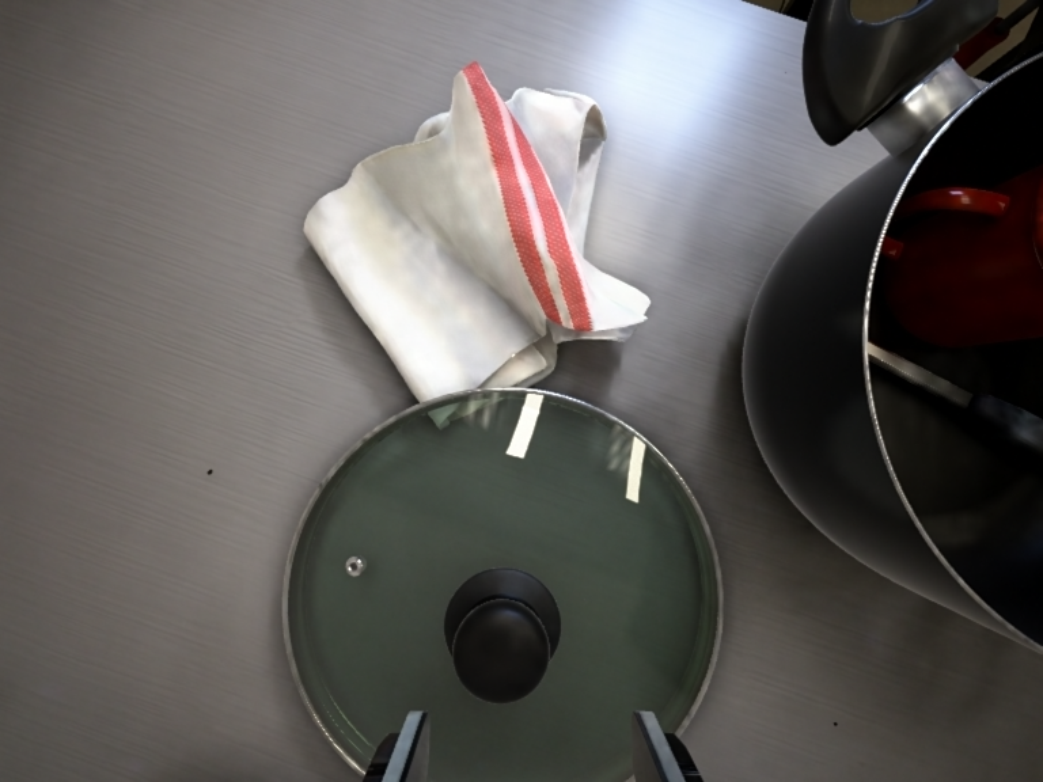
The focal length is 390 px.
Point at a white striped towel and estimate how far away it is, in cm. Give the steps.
Position in the image: (489, 307)
Edge pixels: (368, 326), (598, 167)
Size in the image = sqrt((598 - 368)**2 + (326 - 167)**2) = 280 px
Physical size ~ 16.8 cm
Distance from the camera = focal length * physical size / size in the image = 390 * 16.8 / 280 = 23.4 cm
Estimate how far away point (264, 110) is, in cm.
25.3
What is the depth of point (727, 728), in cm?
23.6
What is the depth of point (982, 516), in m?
0.24
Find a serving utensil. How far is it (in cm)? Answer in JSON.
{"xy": [975, 406], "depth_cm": 22.7}
